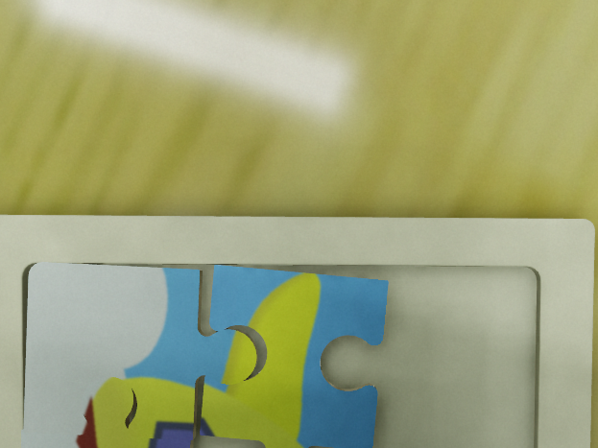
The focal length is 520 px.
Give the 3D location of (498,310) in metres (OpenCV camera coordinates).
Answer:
(0.036, 0.016, 0.089)

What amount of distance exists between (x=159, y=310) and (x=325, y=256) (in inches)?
1.20

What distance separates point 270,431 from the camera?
0.088m

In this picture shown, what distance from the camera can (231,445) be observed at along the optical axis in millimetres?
90

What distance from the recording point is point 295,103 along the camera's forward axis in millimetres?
99

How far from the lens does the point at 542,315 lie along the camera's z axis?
0.284 feet

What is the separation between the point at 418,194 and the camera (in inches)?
3.76

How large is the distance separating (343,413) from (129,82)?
0.234 ft

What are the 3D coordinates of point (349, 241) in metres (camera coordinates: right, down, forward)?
(0.009, 0.004, 0.091)

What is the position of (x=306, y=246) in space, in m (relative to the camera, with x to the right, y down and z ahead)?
(0.002, 0.004, 0.091)

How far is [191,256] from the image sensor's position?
0.092m

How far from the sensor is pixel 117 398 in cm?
9.0

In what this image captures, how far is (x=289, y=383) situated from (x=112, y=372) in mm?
31

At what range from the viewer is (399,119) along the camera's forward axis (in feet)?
0.319

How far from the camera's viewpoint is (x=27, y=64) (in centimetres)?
10.4
